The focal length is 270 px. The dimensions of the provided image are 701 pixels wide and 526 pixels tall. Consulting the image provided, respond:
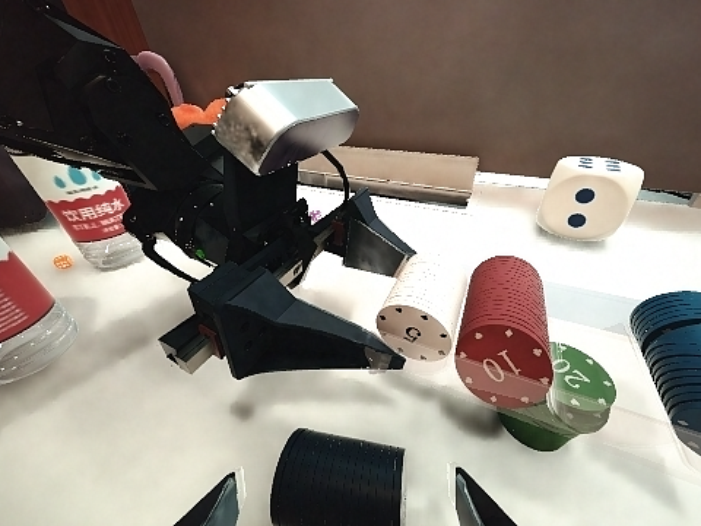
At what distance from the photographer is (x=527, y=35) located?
0.366m

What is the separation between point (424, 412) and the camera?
0.170 m

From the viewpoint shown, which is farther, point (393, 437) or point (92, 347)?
point (92, 347)

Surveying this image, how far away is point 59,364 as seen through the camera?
0.730 feet

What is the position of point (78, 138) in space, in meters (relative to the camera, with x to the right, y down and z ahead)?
(-0.127, -0.059, 0.138)

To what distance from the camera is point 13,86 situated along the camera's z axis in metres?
0.123

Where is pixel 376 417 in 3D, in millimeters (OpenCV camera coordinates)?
(18, 97, 171)

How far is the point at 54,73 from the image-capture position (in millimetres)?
127

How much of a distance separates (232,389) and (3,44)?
0.199 metres

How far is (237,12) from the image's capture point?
21.17 inches

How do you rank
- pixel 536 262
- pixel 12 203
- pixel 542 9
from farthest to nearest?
1. pixel 12 203
2. pixel 542 9
3. pixel 536 262

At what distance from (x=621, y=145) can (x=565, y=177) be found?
189mm

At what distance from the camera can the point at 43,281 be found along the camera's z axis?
1.035 feet

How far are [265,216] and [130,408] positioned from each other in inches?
6.12

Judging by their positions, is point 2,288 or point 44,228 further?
point 44,228

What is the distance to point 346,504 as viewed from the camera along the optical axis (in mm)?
110

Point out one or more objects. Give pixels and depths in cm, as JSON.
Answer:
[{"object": "white cube", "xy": [593, 193], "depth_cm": 28.5}, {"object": "long rectangular strip", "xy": [454, 177], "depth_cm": 46.8}]

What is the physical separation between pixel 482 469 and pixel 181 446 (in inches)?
6.74
